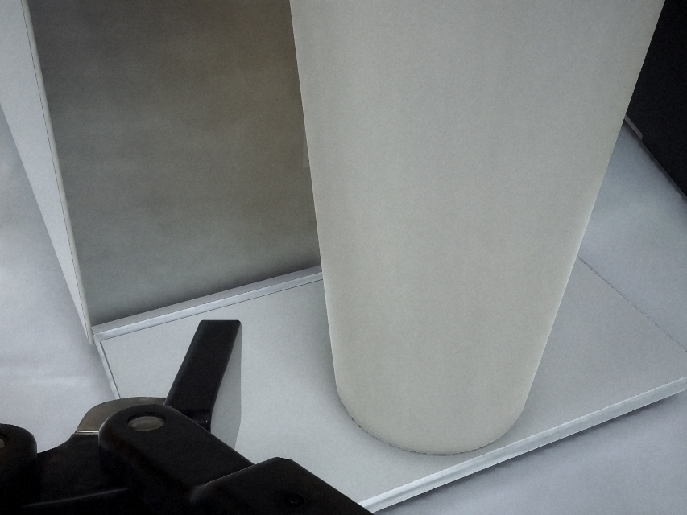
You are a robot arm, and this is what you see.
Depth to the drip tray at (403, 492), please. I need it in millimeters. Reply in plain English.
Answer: Approximately 242 millimeters.
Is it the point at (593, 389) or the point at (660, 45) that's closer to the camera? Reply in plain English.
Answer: Looks like the point at (593, 389).
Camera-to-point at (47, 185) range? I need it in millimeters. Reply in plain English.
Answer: Around 289 millimeters.
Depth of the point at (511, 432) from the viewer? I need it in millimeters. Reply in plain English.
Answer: Roughly 260 millimeters.
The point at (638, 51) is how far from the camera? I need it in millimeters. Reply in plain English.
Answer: Around 181 millimeters.
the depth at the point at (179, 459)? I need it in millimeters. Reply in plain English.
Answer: 103 millimeters from the camera.
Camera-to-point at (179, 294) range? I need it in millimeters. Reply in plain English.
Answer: Roughly 300 millimeters from the viewpoint.
